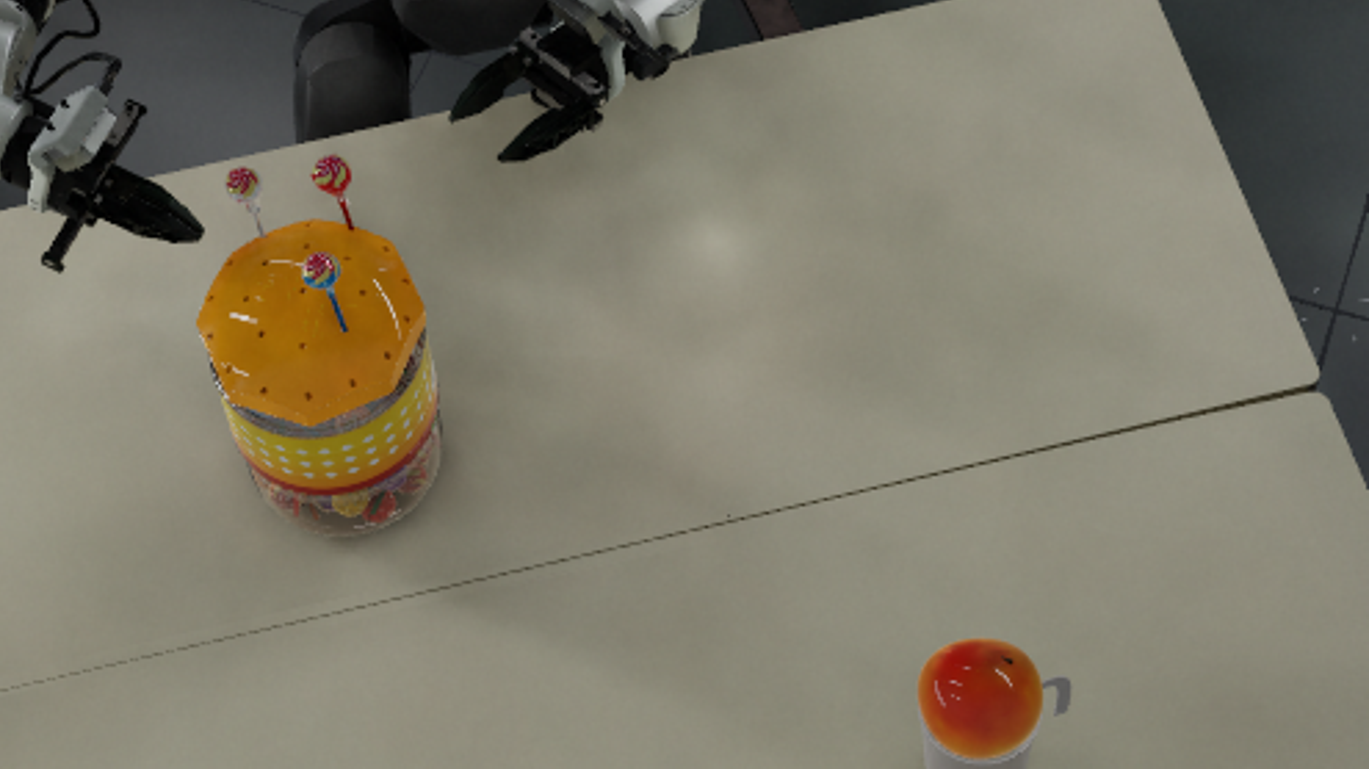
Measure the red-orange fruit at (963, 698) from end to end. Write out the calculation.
True size ≈ 7.6 cm
Edges: (918, 698), (1041, 698)
Size in the image = 1041 − 918 = 123 px
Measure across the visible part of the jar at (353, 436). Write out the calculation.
True size ≈ 14.3 cm
Edges: (240, 454), (441, 423)
Size in the image = √((441 − 240)² + (454 − 423)²) = 203 px
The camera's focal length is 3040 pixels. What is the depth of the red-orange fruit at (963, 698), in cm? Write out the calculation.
Distance = focal length × true size / size in the image = 3040 × 7.6 / 123 = 187.8 cm
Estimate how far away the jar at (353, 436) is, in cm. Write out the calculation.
Distance = focal length × true size / size in the image = 3040 × 14.3 / 203 = 214.1 cm
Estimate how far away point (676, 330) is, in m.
2.218
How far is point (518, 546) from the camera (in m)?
2.127
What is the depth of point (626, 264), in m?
2.256
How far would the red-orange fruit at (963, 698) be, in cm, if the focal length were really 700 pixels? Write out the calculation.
Distance = focal length × true size / size in the image = 700 × 7.6 / 123 = 43.3 cm
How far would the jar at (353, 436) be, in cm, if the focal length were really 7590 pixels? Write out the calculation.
Distance = focal length × true size / size in the image = 7590 × 14.3 / 203 = 534.7 cm
